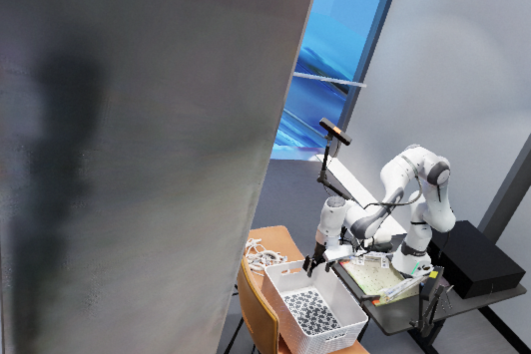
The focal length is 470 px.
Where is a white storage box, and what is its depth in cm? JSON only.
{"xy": [296, 283], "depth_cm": 208.2}
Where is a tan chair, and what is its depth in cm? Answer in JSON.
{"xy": [267, 331], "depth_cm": 160.9}
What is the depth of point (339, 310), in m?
1.988
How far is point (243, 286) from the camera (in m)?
1.773
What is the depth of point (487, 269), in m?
2.440
